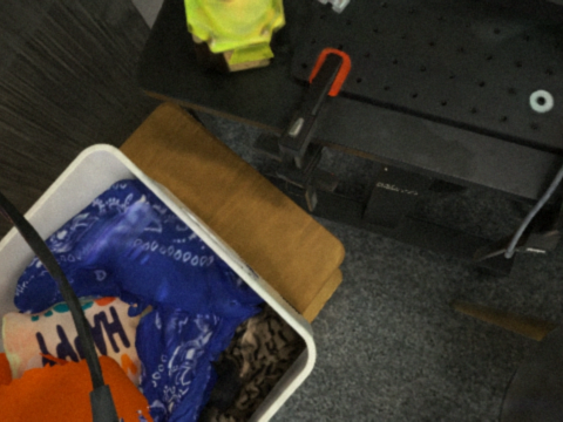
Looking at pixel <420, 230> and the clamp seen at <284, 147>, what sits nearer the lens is the clamp seen at <284, 147>.
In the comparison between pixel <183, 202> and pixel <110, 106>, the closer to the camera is pixel <183, 202>.
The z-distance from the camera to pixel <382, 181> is 806 mm.
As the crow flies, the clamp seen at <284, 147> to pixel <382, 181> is 420 mm.
